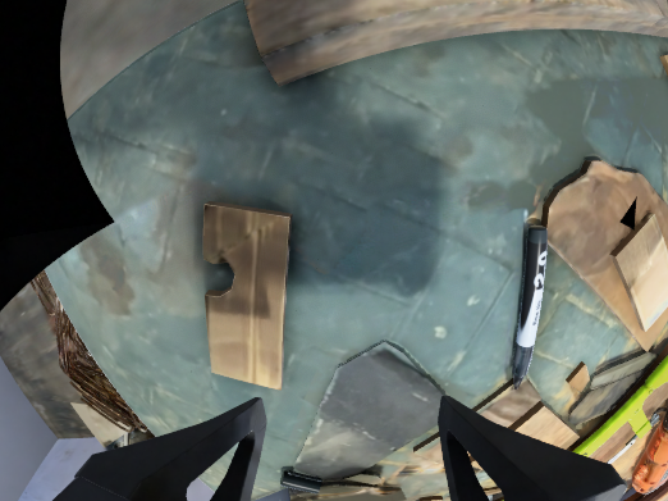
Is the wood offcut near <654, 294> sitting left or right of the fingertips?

right

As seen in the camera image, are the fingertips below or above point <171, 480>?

above

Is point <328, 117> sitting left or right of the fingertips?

left

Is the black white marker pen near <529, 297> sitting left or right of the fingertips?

right

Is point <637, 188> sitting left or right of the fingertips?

right

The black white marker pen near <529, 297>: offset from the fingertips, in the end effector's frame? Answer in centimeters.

10.1 to the right, 2.6 up, 5.9 forward

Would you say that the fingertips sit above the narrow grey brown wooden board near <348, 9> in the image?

no

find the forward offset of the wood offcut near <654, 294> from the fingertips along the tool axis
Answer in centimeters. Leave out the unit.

6.4

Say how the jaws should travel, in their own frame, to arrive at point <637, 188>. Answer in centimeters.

18.8 to the right, 9.8 up, 6.1 forward

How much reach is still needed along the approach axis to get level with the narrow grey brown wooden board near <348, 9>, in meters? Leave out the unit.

0.026

